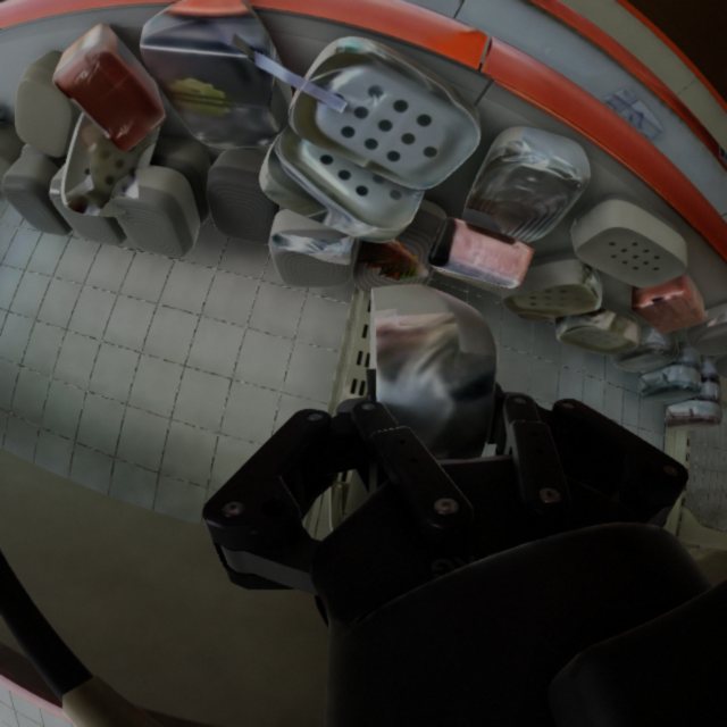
> Give the range difference of the clear lidded soap dish at (507,194) relative to point (300,448).
A: 17 cm B: 27 cm
A: 17 cm
> How much distance separates the camera from the dark red block at (117,84)?
A: 16 cm B: 8 cm
A: 16 cm
> Of point (546,631) and point (354,209), which lies nearer to the camera?
A: point (354,209) B: point (546,631)
B: point (546,631)
> Point (407,203) or point (233,498), farther from camera?
A: point (233,498) B: point (407,203)
B: point (407,203)
> Give me the range from the camera to point (295,470).
A: 22 cm B: 10 cm
B: 10 cm
> How far back from the lens is point (268,476)?
A: 5 cm B: 2 cm C: 9 cm D: 1 cm
C: 9 cm
